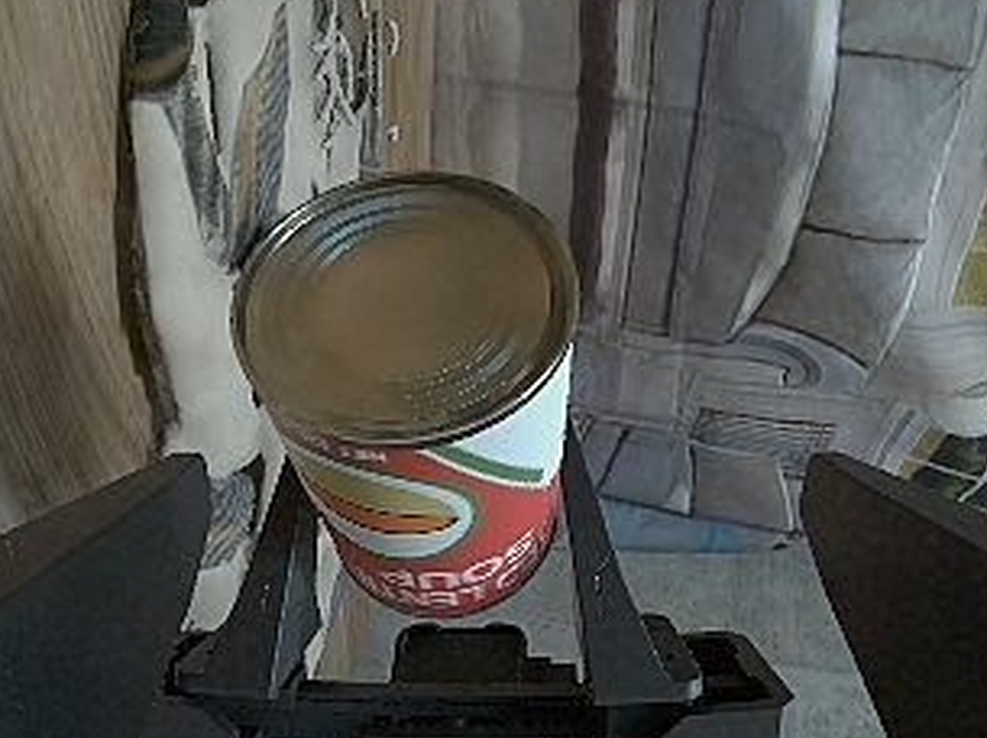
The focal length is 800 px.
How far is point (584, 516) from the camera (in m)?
0.198
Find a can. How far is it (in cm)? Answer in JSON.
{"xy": [412, 325], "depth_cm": 14.9}
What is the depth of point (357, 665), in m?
1.015
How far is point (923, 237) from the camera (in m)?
0.720
